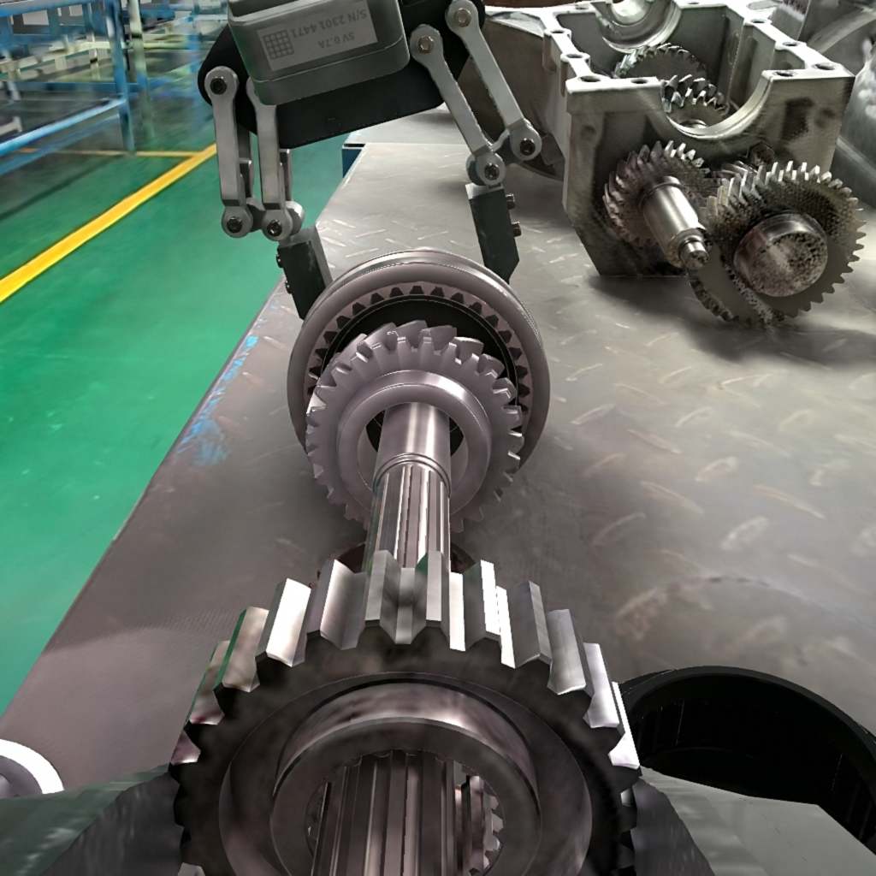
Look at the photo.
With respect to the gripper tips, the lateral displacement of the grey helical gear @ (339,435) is 22 mm to the left.
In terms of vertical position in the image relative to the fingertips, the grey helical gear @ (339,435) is further up.
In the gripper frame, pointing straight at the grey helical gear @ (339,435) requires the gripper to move up.
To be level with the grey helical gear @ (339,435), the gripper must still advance 114 mm.
